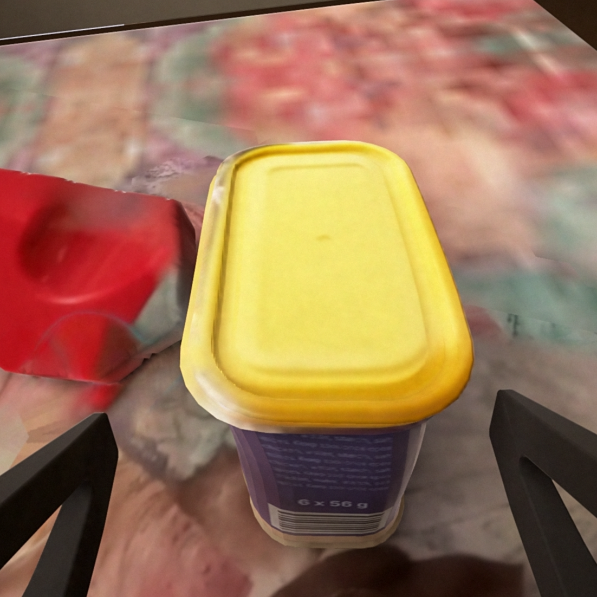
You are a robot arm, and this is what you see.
> Compare the depth of pixel x=304, y=94 and pixel x=545, y=550. Which is farther?
[A] pixel x=304, y=94
[B] pixel x=545, y=550
A
> What is the depth value of pixel x=544, y=449?
[A] 8.9 centimetres
[B] 18.7 centimetres
[C] 39.2 centimetres
A
> In the actual world, pixel x=304, y=94 is how far from pixel x=228, y=111?
[A] 5.8 centimetres
[B] 9.2 centimetres
A
